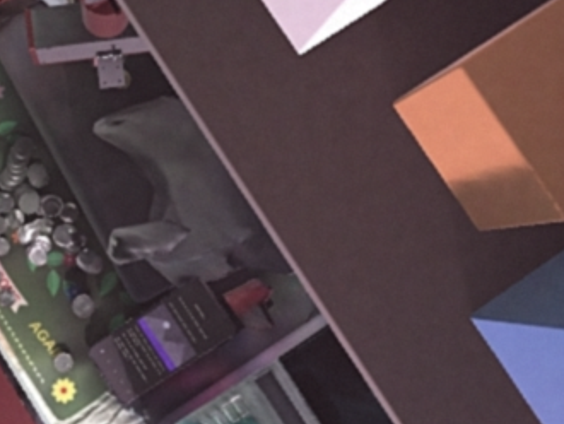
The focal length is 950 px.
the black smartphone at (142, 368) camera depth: 110.3 centimeters
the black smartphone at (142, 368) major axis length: 16.3 centimeters
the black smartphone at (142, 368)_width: 7.9 centimeters
